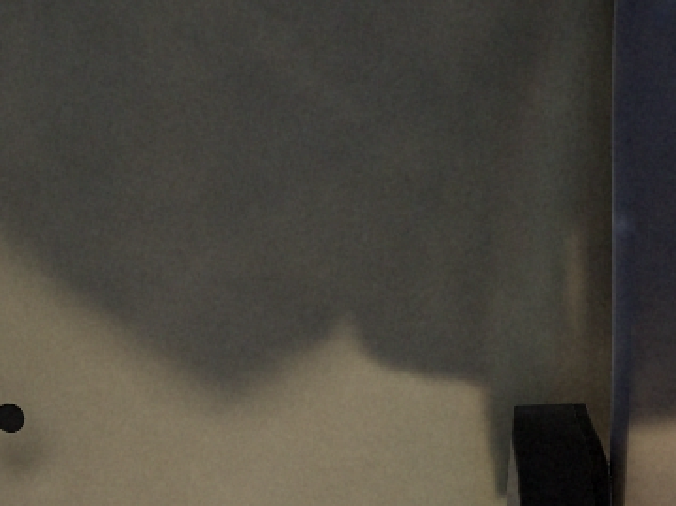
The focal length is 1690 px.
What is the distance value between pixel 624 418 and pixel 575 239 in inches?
1.06

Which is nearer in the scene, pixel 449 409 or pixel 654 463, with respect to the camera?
pixel 654 463

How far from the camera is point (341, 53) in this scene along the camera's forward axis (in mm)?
168

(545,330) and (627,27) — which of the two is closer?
(627,27)

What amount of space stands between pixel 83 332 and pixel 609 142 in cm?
5.8

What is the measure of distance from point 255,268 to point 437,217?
0.02 m

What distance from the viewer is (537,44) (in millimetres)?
166

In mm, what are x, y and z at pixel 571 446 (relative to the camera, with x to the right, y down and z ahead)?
(21, 18, 153)

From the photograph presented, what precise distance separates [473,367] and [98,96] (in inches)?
1.86

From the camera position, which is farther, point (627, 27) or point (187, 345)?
point (187, 345)

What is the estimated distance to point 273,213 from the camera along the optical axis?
17.3 centimetres

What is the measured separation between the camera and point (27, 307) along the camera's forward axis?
177 mm

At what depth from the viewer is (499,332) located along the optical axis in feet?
0.57

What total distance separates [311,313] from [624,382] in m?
0.04

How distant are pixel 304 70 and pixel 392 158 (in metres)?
0.01

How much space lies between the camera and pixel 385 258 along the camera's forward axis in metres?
0.17

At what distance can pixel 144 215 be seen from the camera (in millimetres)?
173

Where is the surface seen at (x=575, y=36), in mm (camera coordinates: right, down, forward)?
(23, -21, 166)

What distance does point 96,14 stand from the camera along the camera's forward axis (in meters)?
0.17

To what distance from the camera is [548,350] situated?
175 millimetres

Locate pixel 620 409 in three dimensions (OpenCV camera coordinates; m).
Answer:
(0.025, 0.014, 0.150)
